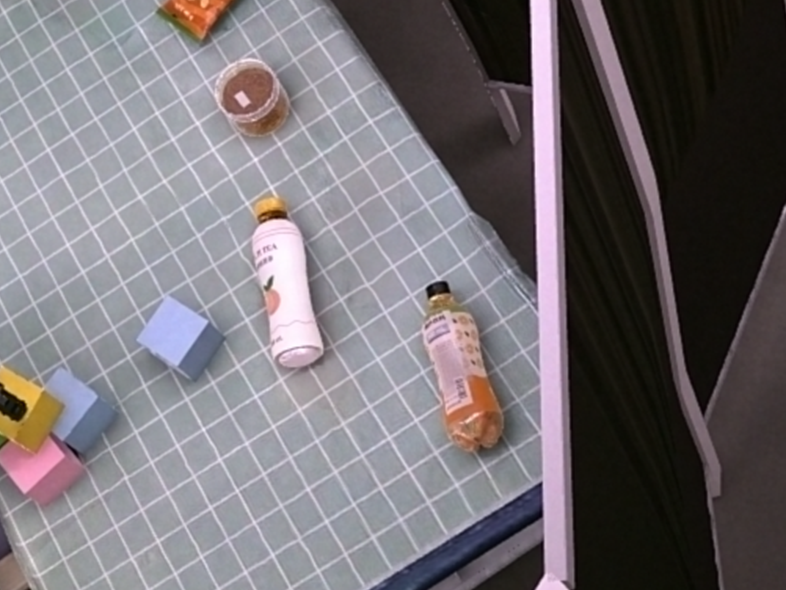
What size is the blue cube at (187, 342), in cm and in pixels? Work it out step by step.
Actual size ≈ 9.4 cm
Opposite edges: (152, 317), (211, 359)
Apparent size = √((211 − 152)² + (359 − 317)²) = 72 px
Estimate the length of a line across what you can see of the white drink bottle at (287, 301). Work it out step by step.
Actual size ≈ 20.7 cm
Opposite edges: (270, 210), (300, 365)
Apparent size = √((300 − 270)² + (365 − 210)²) = 158 px
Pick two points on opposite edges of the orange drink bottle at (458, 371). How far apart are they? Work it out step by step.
Actual size ≈ 5.6 cm
Opposite edges: (437, 378), (482, 365)
Apparent size = √((482 − 437)² + (378 − 365)²) = 47 px
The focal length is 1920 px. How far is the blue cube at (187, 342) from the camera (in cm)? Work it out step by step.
Depth = focal length × actual size / apparent size = 1920 × 9.4 / 72 = 250.7 cm
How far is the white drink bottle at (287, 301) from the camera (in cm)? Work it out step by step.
Depth = focal length × actual size / apparent size = 1920 × 20.7 / 158 = 251.5 cm
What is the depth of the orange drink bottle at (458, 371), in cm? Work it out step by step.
Depth = focal length × actual size / apparent size = 1920 × 5.6 / 47 = 228.8 cm
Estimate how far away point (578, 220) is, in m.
1.411
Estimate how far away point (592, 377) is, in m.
1.411
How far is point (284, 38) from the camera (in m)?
2.588
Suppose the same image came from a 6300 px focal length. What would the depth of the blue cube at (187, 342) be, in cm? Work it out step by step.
Depth = focal length × actual size / apparent size = 6300 × 9.4 / 72 = 822.5 cm
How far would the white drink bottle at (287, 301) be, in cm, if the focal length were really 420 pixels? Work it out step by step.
Depth = focal length × actual size / apparent size = 420 × 20.7 / 158 = 55.0 cm
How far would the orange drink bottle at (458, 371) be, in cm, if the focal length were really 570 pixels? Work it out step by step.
Depth = focal length × actual size / apparent size = 570 × 5.6 / 47 = 67.9 cm
